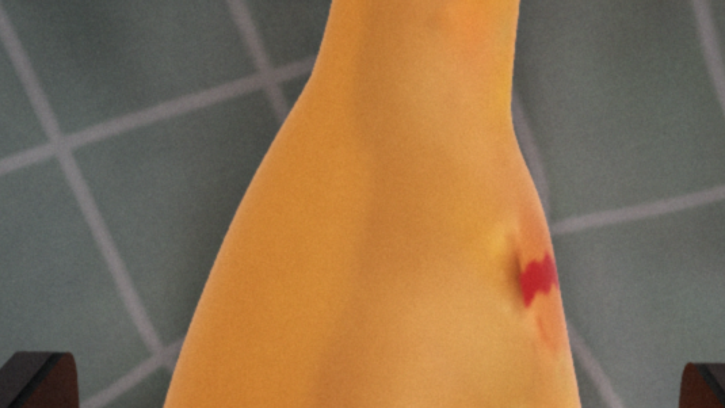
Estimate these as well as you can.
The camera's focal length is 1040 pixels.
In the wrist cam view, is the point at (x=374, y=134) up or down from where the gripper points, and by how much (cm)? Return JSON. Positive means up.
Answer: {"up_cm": 3.9}
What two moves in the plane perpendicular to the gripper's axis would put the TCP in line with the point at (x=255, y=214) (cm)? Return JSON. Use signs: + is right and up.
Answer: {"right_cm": -1.9, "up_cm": 2.6}
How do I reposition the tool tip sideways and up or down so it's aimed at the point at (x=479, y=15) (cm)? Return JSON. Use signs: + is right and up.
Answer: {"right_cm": 1.4, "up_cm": 5.5}
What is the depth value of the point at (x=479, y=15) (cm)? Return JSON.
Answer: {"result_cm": 14.9}
